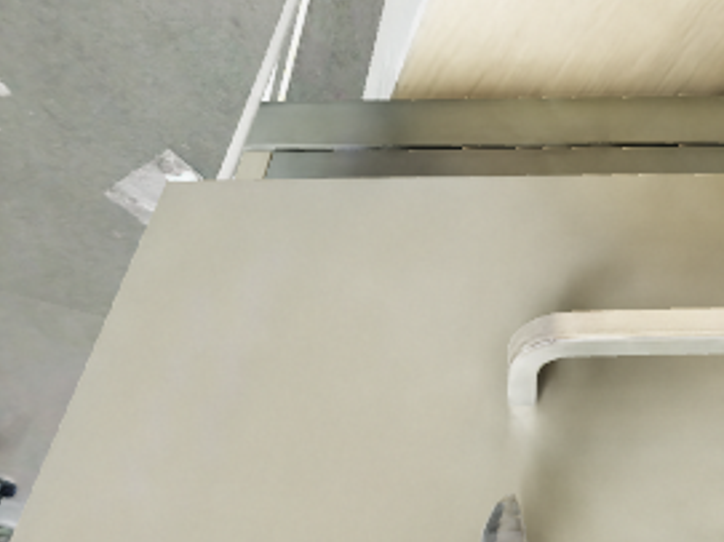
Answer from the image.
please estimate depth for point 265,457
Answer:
18.6 cm.
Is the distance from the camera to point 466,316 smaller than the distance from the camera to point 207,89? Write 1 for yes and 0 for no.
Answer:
1
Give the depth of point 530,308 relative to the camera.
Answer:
20.0 cm.
